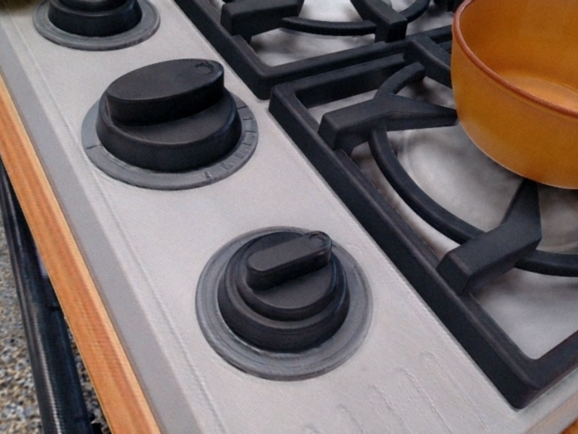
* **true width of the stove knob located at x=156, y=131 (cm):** 5
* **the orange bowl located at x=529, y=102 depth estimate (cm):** 14
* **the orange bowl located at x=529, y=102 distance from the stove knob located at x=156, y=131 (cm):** 11
